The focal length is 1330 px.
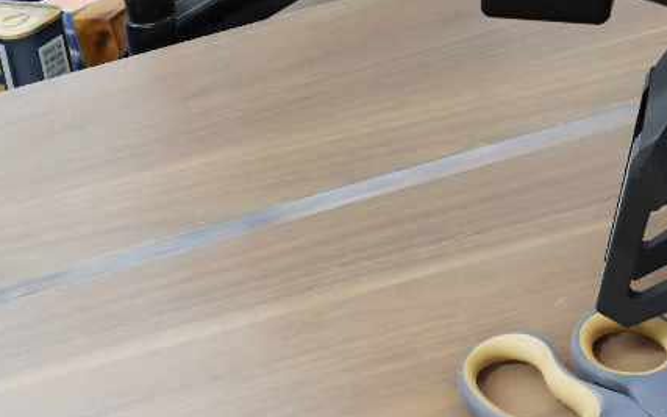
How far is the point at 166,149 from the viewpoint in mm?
747

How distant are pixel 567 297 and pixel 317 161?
0.188 meters

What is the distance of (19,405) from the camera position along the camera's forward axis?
0.558 meters

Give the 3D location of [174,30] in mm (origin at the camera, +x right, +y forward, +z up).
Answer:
(-112, 929, 125)

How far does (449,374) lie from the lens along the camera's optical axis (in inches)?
20.67

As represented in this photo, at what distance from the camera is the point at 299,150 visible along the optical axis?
714mm

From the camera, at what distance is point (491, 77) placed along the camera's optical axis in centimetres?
74.7

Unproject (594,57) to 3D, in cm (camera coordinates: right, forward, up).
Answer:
(14.2, 74.4, 8.3)

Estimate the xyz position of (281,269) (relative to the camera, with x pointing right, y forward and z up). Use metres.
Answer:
(-0.024, 0.614, -0.028)

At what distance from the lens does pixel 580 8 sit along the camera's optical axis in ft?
1.436

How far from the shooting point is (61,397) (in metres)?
0.558

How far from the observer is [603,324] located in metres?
0.522

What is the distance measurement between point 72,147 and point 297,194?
0.560 ft

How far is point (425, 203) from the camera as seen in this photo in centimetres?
64.1

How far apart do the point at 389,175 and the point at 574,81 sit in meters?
0.123
